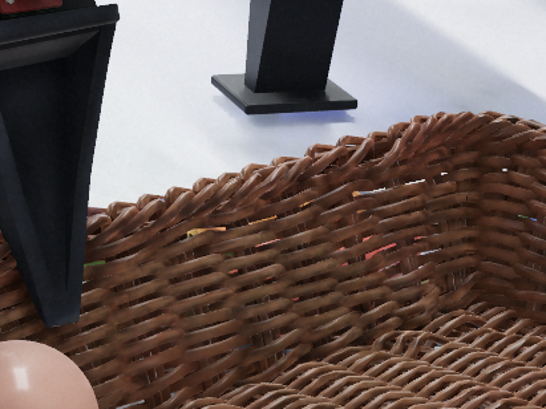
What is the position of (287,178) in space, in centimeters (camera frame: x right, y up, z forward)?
(0.4, 0.8, 57.4)

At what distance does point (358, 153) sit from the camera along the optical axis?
595mm

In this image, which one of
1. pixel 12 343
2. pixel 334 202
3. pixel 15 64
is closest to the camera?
pixel 12 343

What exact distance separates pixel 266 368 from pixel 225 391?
0.019 m

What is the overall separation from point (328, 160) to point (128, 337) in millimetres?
98

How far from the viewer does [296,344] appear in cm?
56.6

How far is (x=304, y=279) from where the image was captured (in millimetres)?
573

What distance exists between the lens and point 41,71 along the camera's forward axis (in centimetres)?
51.7

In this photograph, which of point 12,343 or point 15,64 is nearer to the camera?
point 12,343

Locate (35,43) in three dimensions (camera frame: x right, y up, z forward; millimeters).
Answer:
(-63, 43, 497)

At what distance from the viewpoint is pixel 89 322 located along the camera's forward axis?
1.696ft

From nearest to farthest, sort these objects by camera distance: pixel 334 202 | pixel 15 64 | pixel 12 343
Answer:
pixel 12 343, pixel 15 64, pixel 334 202

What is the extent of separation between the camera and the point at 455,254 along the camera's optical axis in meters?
0.614

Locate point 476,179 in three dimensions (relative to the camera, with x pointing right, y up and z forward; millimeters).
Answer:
(68, 8, 626)

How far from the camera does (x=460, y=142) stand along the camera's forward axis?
627 millimetres

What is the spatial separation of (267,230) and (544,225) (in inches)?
3.88

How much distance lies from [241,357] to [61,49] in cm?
10.5

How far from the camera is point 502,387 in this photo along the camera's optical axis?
0.548 metres

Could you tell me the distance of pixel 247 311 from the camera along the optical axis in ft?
1.813

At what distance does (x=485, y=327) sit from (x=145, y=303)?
125 mm

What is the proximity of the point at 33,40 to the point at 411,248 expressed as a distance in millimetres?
160

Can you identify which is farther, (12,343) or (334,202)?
(334,202)
